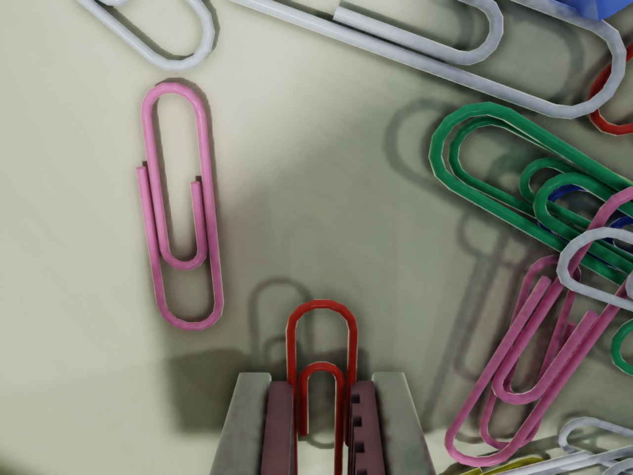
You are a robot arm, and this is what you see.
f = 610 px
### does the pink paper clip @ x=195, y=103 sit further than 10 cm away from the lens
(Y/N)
N.

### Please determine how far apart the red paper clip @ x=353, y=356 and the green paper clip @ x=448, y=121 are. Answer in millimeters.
~31 mm.

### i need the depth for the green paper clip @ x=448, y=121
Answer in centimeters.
~6.5 cm.

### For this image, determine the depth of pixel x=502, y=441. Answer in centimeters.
~9.3 cm.

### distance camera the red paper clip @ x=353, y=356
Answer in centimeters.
~7.7 cm.

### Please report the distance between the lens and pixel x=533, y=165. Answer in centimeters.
~7.0 cm.

